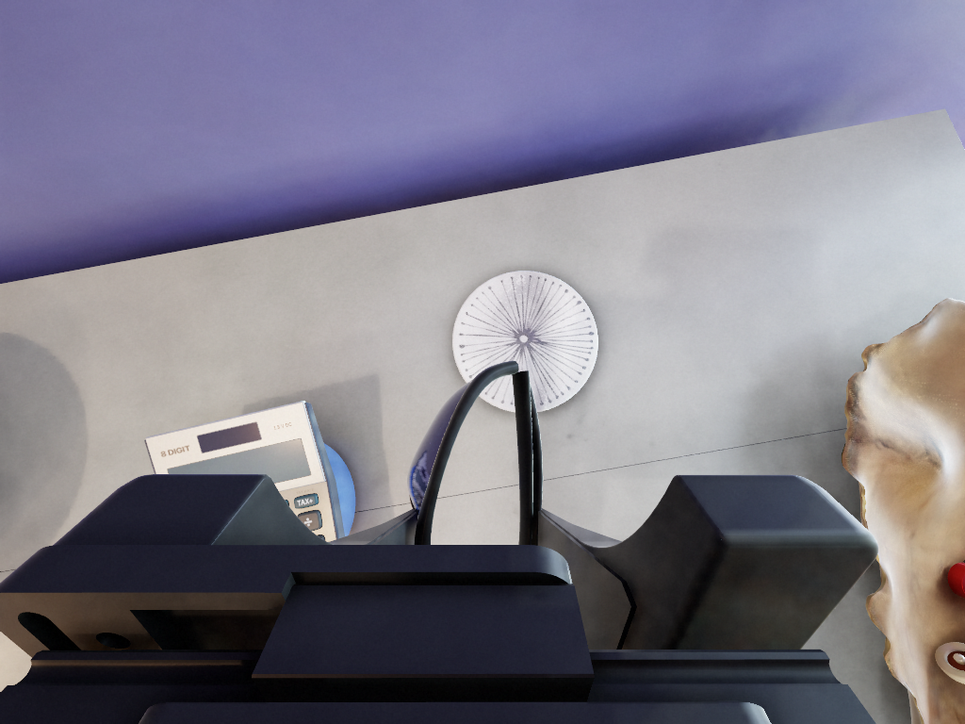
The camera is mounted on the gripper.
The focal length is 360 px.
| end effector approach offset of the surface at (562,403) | 4.2 inches |
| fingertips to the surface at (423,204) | 11.0 inches |
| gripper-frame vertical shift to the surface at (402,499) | 2.8 inches down |
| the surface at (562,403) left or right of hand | right |
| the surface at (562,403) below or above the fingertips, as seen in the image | above |
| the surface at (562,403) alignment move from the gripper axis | 2.3 inches right and 0.6 inches down |
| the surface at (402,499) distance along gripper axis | 2.8 inches |
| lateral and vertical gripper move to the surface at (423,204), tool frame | 2.0 inches left and 4.1 inches up |
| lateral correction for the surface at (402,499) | 2.1 inches left |
